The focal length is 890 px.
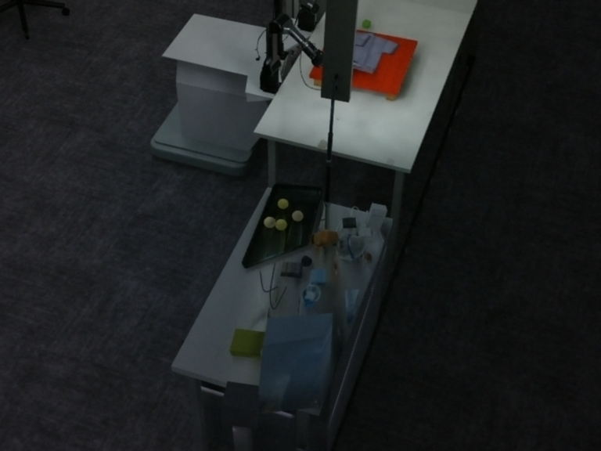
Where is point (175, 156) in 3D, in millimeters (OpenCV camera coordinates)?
(-732, -406, 5220)

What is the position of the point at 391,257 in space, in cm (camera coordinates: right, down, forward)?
(48.1, 16.7, 469.7)

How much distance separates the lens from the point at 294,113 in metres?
4.458

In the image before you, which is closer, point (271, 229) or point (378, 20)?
point (271, 229)

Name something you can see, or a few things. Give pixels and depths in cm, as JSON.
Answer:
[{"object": "board", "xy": [391, 77], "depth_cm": 453.9}]

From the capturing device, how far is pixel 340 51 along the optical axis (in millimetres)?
3863

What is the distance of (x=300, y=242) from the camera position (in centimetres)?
387.0

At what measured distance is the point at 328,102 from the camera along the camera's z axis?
4516mm

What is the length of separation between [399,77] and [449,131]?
3.378 feet

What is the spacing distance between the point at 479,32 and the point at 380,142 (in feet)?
6.205

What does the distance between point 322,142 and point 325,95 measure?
13.22 inches

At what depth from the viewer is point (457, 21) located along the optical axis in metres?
5.034

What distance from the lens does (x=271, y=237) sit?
12.754 ft

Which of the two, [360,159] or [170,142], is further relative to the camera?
[170,142]

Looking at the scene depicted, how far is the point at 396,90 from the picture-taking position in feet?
14.658

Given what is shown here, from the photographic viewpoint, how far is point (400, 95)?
456.7cm

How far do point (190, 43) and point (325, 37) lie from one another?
127.8 centimetres

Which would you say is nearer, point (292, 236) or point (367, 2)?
point (292, 236)
